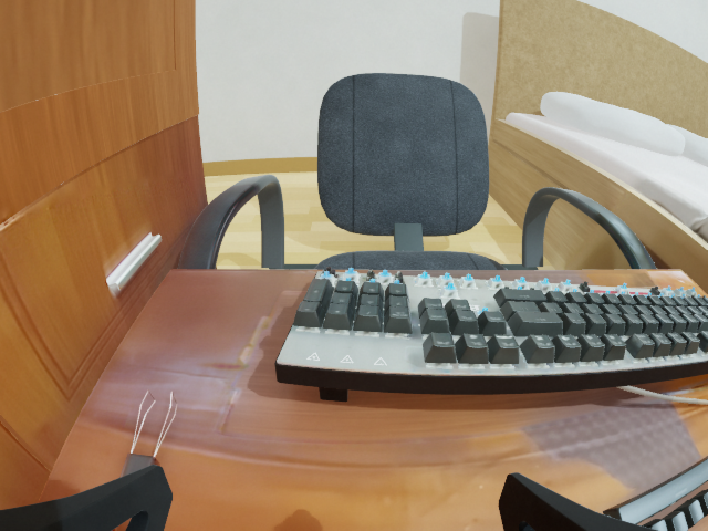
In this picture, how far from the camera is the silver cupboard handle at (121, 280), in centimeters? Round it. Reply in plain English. The silver cupboard handle at (121, 280) is at a depth of 31 centimeters.
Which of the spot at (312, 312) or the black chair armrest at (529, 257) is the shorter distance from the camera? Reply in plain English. Comparing how far the spot at (312, 312) and the black chair armrest at (529, 257) are from the camera, the nearer is the spot at (312, 312).
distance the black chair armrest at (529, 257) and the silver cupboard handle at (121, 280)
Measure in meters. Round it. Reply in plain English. Between the black chair armrest at (529, 257) and the silver cupboard handle at (121, 280), the distance is 0.82 meters.
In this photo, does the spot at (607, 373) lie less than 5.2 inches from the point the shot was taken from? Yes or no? no
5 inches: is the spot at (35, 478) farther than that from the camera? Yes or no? yes
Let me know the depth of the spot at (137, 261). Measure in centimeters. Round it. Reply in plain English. The spot at (137, 261) sits 34 centimeters from the camera.
